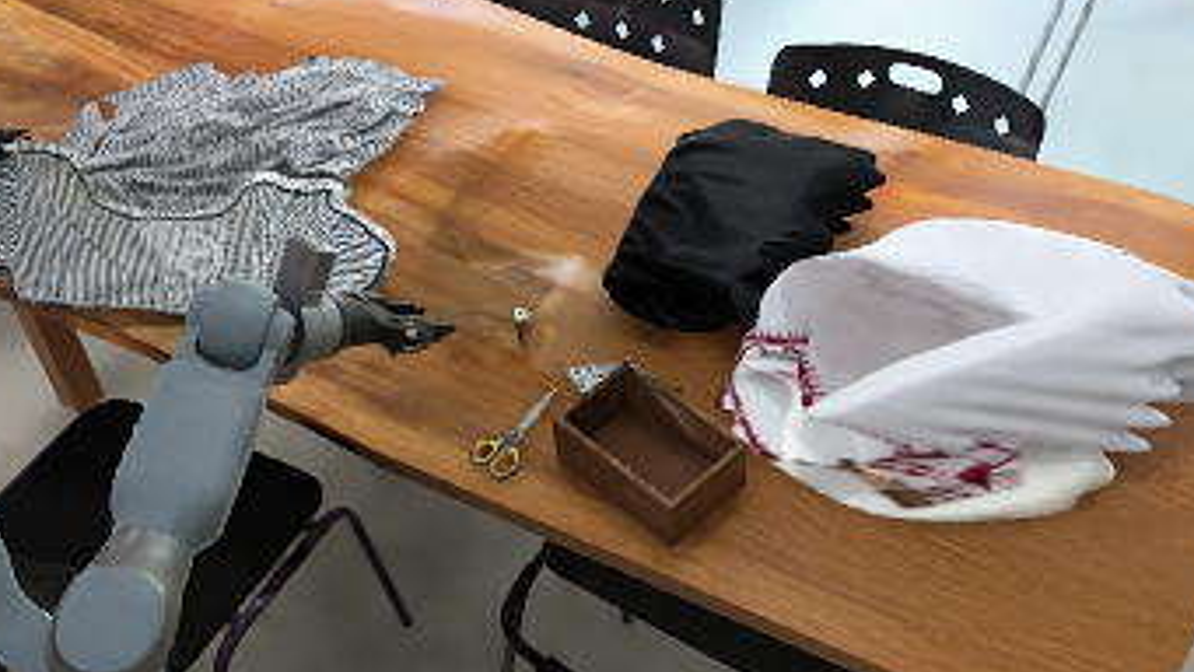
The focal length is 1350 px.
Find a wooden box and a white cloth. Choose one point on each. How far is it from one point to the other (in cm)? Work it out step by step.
Wooden box: at (625, 449), depth ≈ 169.1 cm
White cloth: at (908, 379), depth ≈ 156.7 cm
Gap in the image plane ≈ 33.8 cm
Depth gap = 169.1 − 156.7 = 12.4 cm
Distance = √(gap in the image plane² + depth gap²) = √(33.8² + 12.4²) = 36.0 cm
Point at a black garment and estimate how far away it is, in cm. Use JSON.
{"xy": [768, 197], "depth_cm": 180.3}
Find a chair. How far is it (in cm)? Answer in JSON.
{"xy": [250, 554], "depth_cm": 198.5}
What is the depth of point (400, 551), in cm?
256.4
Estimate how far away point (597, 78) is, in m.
2.180
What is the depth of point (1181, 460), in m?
1.667
